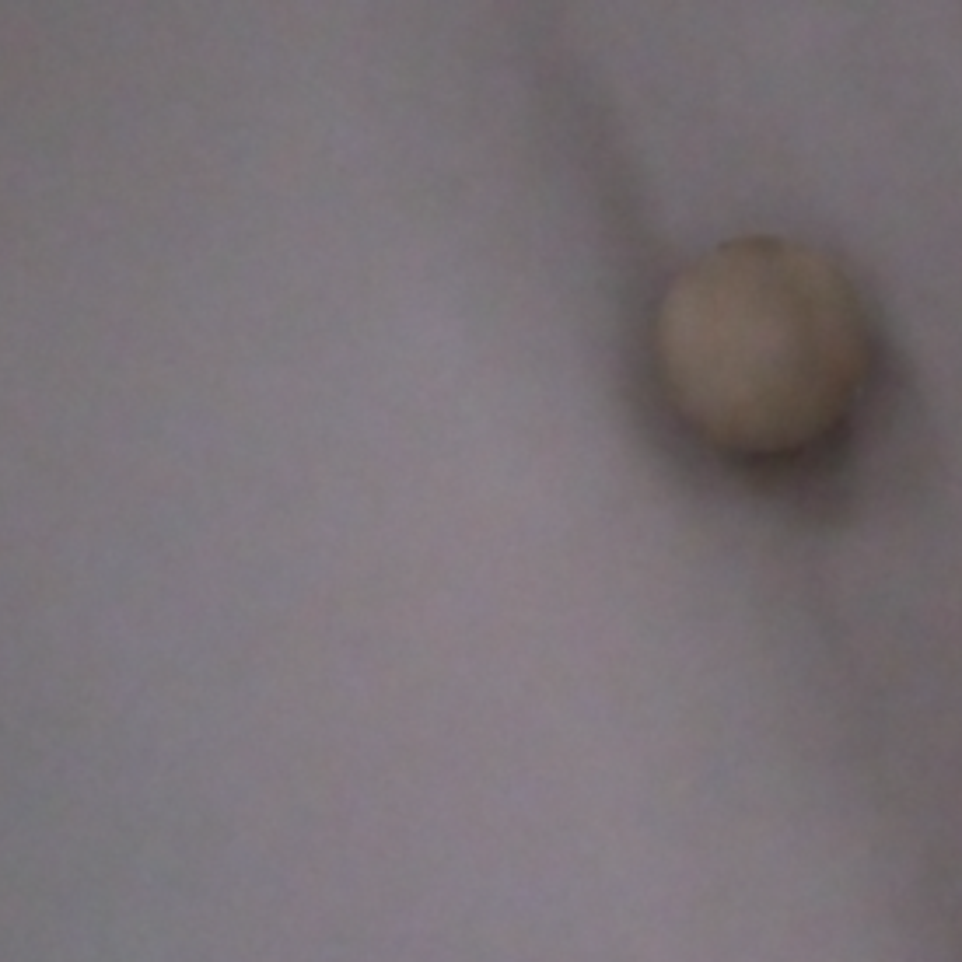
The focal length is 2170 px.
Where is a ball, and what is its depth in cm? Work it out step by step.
Location: (722, 358)
Edge pixels: (762, 235), (762, 451)
Apparent size = 451 - 235 = 216 px
Actual size: about 3.9 cm
Depth = focal length * actual size / apparent size = 2170 * 3.9 / 216 = 39.2 cm
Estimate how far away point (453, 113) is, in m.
0.441
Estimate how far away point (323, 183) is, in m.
0.438
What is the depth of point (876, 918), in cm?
40.7
